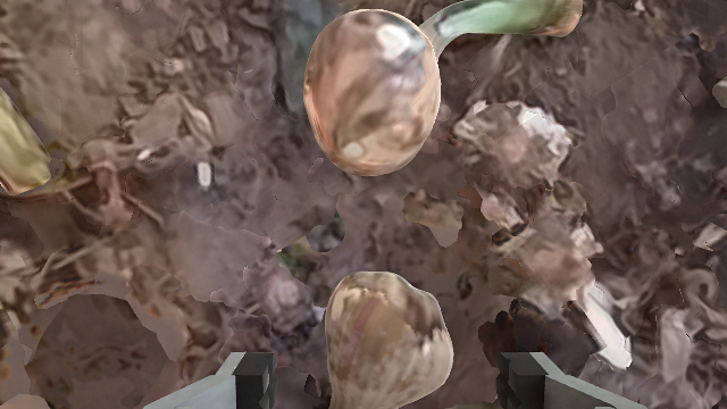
Moving straight along its axis, the tool tip reaches the level of the point at x=354, y=280 after 1 centimeter.
Moving straight along its axis, the tool tip reaches the level of the point at x=32, y=148 after 2 centimeters.
For the TCP to aim directly at the point at x=329, y=359, the required in-plane correction is 2 centimeters left and 0 centimeters up.
Relative to the gripper, the point at x=354, y=280 is on the left.
